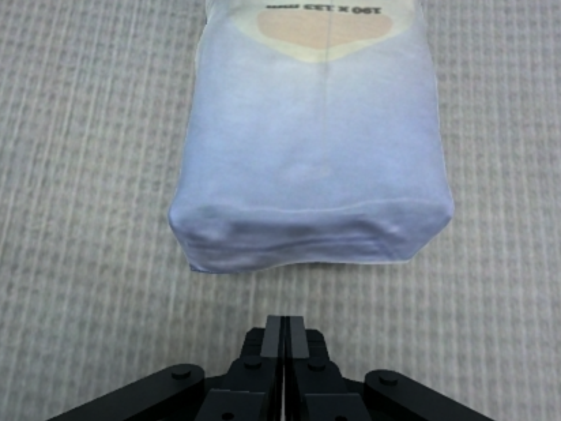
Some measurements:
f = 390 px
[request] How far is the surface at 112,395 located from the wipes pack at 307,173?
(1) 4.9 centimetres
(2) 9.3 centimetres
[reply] 2
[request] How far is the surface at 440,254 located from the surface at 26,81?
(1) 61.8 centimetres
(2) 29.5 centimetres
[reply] 2
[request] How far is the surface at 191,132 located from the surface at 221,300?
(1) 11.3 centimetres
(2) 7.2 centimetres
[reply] 1
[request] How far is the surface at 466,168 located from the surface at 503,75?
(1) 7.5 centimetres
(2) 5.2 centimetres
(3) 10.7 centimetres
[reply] 1
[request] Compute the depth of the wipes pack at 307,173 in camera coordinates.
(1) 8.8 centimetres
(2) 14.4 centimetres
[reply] 2
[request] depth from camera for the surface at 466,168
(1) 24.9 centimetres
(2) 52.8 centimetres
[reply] 1
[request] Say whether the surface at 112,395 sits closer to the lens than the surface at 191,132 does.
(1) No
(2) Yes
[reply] 2
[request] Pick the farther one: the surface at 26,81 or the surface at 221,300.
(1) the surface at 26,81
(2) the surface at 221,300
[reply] 1
